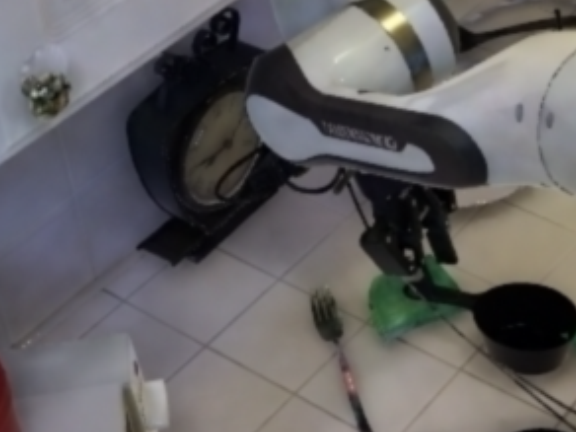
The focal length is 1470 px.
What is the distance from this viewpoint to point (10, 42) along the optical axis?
872 millimetres

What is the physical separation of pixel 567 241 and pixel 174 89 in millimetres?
428

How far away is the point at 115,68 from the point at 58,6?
0.222 feet

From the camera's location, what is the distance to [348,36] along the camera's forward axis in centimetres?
113.4

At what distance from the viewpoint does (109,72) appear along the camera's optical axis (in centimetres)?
94.7

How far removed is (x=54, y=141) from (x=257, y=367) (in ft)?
0.938

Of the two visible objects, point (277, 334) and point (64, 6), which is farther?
point (277, 334)

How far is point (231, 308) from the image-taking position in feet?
4.859

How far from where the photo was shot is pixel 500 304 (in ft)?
4.614

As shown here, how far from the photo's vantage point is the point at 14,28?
2.856ft

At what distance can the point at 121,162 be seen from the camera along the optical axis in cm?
148.5

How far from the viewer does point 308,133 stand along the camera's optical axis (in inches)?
43.68

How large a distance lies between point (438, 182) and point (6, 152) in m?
0.297

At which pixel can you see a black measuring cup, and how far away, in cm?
(527, 316), 141.3 cm

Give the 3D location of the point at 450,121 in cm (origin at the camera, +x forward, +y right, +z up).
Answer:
(98.9, 11.0, 6.4)

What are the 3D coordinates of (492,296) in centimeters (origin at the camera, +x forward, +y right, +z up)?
(139.9, 19.5, -7.7)
